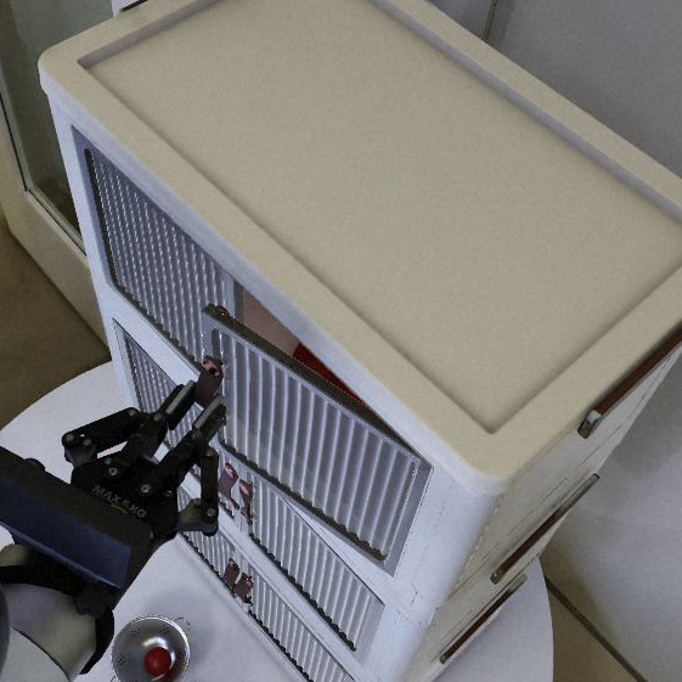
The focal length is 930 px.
Can you estimate how far the toy tomato at (x=151, y=661) is from the white stacked storage cabinet at (x=305, y=648)? (Unit: inches) Answer in JSON. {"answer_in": 8.8}
Tell me if the spot at pixel (x=44, y=57) is beyond 14 inches from the camera. Answer in JSON. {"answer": true}
What's the distance to the toy tomato at (x=151, y=661) from the camera position? (Unit: inches) Answer in JSON. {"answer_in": 47.8}
Check: the small colander at (x=157, y=632) nearer than 20 inches to camera? Answer in JSON. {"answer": false}
